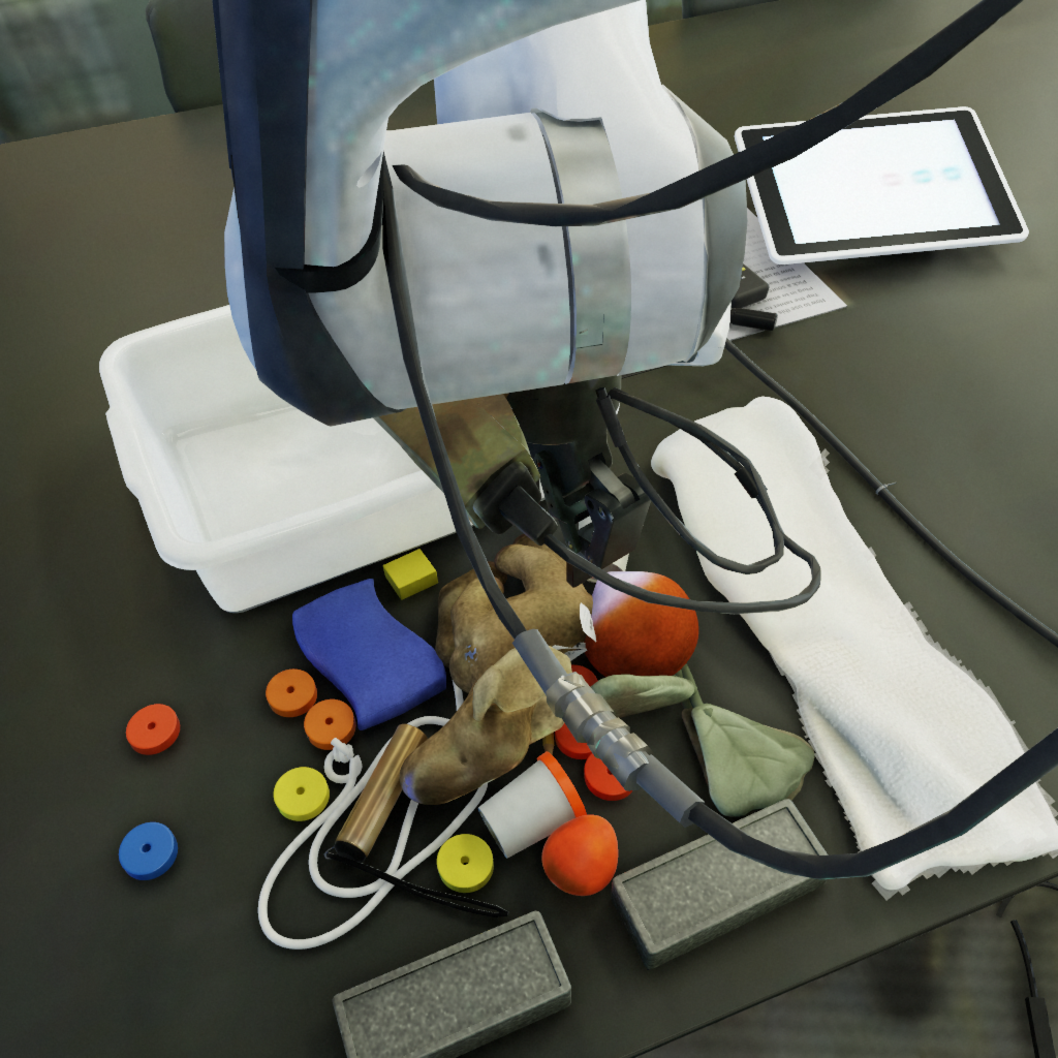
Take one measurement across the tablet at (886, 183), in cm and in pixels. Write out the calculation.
Physical span ≈ 26.5 cm
Edge pixels: (752, 196), (1003, 173)
Span in pixels = √((1003 − 752)² + (196 − 173)²) = 252 px
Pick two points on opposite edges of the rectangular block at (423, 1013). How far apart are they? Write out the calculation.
Physical span ≈ 12.5 cm
Edge pixels: (344, 1047), (558, 957)
Span in pixels = √((558 − 344)² + (1047 − 957)²) = 232 px
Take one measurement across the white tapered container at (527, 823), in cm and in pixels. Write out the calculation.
Physical span ≈ 3.9 cm
Edge pixels: (507, 784), (543, 837)
Span in pixels = √((543 − 507)² + (837 − 784)²) = 64 px
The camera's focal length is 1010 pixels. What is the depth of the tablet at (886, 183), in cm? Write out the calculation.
Distance from the camera = focal length × physical span / span in pixels = 1010 × 26.5 / 252 = 106.2 cm
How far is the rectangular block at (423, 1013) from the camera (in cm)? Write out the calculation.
Distance from the camera = focal length × physical span / span in pixels = 1010 × 12.5 / 232 = 54.4 cm
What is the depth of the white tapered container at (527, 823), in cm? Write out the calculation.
Distance from the camera = focal length × physical span / span in pixels = 1010 × 3.9 / 64 = 61.5 cm
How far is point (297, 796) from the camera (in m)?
0.662
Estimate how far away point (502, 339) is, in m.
0.336
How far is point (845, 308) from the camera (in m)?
1.004
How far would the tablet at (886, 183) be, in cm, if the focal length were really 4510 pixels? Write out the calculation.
Distance from the camera = focal length × physical span / span in pixels = 4510 × 26.5 / 252 = 474.3 cm
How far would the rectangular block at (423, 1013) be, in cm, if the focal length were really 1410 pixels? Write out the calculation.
Distance from the camera = focal length × physical span / span in pixels = 1410 × 12.5 / 232 = 76.0 cm
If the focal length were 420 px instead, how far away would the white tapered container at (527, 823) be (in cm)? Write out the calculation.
Distance from the camera = focal length × physical span / span in pixels = 420 × 3.9 / 64 = 25.6 cm
